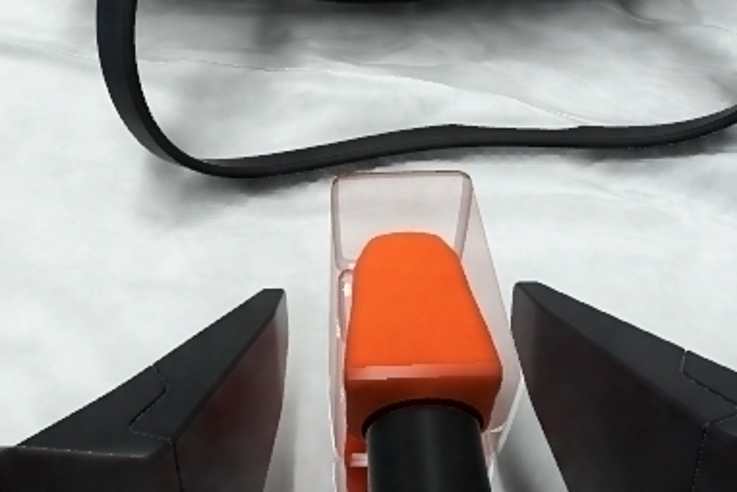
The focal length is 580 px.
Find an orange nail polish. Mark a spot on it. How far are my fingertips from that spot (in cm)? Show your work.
Where the fingertips would meet: at (399, 313), depth ≈ 10.8 cm
Orange nail polish: at (382, 336), depth ≈ 8.3 cm
Ahead = object depth - fingertip depth = 8.3 - 10.8 = -2.5 cm
Right of the fingertips ≈ -0.4 cm
Down from the fingertips ≈ -0.1 cm
Straight-line distance = √(ahead² + right² + down²) = √((-2.5)² + (-0.4)² + (-0.1)²) = 2.5 cm
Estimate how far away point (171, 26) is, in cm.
26.7
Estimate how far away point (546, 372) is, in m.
0.090
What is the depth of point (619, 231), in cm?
17.8
